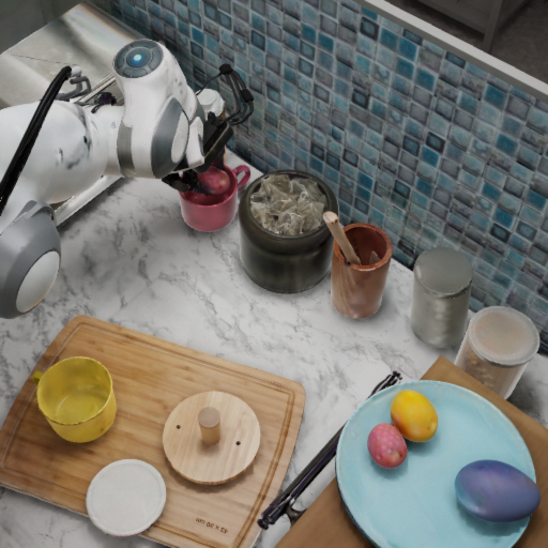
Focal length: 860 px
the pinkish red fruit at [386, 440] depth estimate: 1.11 metres
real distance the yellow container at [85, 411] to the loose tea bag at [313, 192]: 0.50 metres
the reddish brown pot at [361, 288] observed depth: 1.35 metres
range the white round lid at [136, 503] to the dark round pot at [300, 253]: 0.45 metres
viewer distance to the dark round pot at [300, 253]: 1.36 metres
